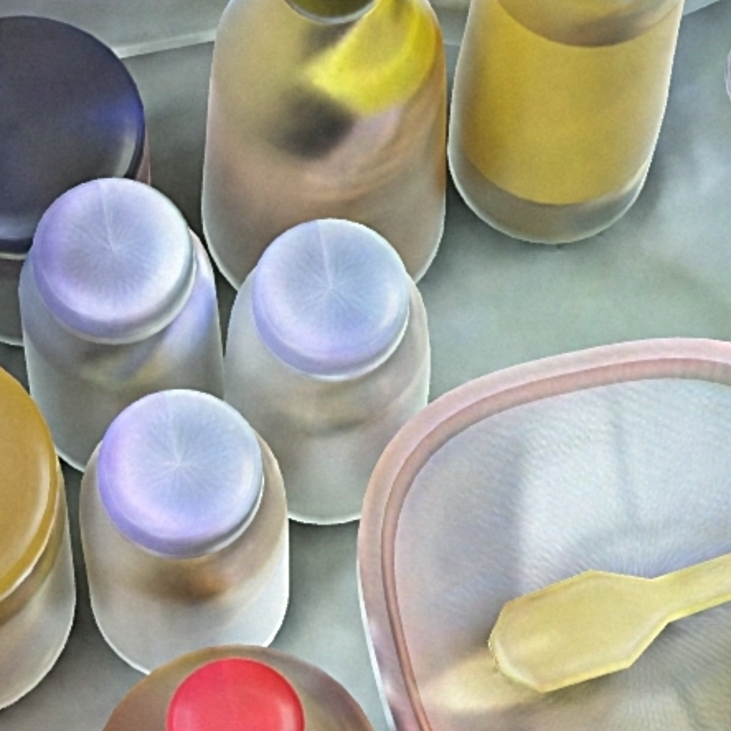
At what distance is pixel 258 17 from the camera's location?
0.867 meters

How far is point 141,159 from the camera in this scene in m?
0.918

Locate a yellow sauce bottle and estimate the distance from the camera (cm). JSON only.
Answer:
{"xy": [593, 33], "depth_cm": 86.9}

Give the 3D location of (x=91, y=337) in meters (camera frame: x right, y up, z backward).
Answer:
(-0.073, 0.007, -0.878)

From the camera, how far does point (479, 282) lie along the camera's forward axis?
99.7 centimetres

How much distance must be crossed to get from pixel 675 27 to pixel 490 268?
0.124 meters

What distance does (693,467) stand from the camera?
897 millimetres

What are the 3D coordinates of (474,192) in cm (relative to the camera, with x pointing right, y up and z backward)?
(3.2, 5.1, -98.8)

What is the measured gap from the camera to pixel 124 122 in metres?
0.917

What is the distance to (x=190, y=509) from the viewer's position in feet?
2.786

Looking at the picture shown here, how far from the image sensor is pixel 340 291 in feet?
2.857

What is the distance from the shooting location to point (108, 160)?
0.913 metres
